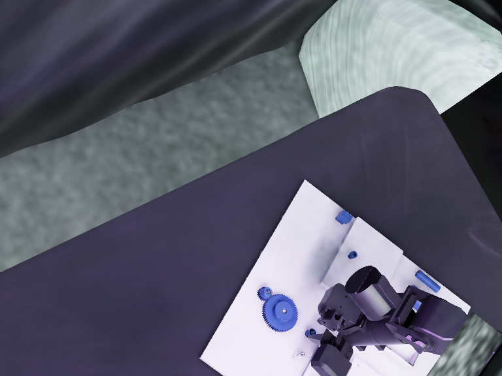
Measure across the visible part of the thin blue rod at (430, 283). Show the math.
Actual size ≈ 5.2 cm
Edges: (416, 272), (439, 290)
Apparent size = √((439 − 416)² + (290 − 272)²) = 29 px
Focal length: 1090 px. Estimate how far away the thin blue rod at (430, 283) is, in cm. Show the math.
Distance = focal length × actual size / apparent size = 1090 × 5.2 / 29 = 195.4 cm
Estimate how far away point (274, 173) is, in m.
1.89
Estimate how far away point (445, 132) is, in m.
2.09
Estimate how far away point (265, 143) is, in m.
2.83
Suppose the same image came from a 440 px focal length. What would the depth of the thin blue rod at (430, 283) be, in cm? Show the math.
Distance = focal length × actual size / apparent size = 440 × 5.2 / 29 = 78.9 cm
